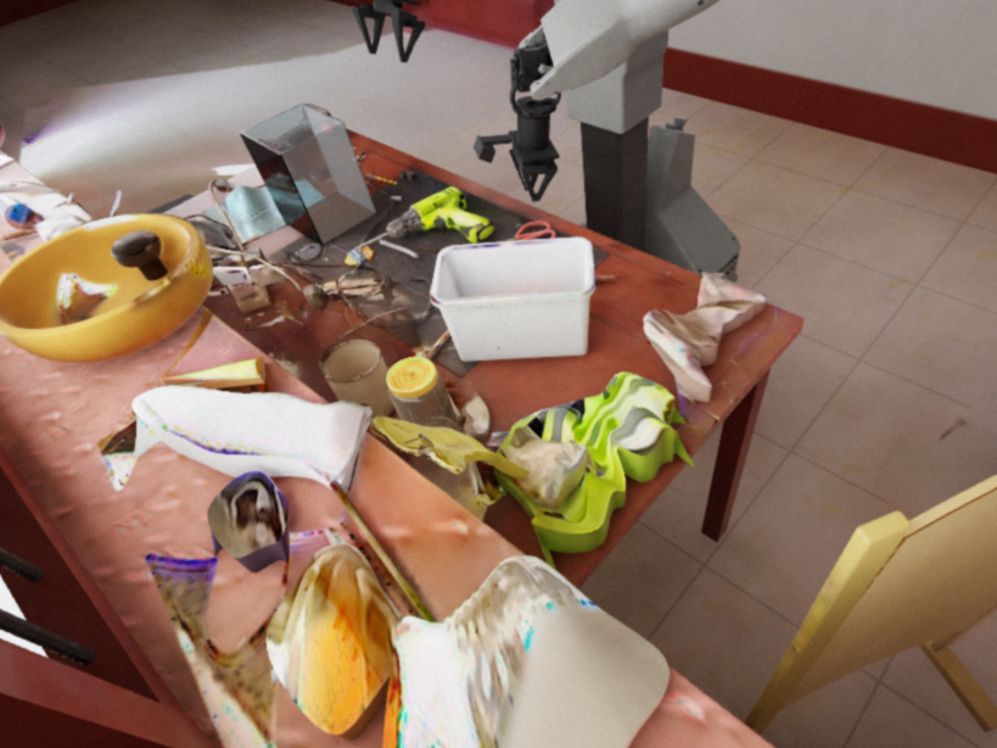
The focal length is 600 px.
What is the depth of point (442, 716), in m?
0.45
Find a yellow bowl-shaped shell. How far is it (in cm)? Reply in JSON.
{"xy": [89, 297], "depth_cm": 84.2}
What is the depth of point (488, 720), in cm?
44.2
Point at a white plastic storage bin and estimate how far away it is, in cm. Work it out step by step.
Location: (502, 300)
Edge pixels: (432, 304), (590, 295)
Span in pixels = √((590 - 432)² + (304 - 295)²) = 158 px
Real span ≈ 23.8 cm
Distance from the camera = focal length · real span / span in pixels = 600 · 23.8 / 158 = 90.4 cm
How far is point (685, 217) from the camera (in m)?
1.70
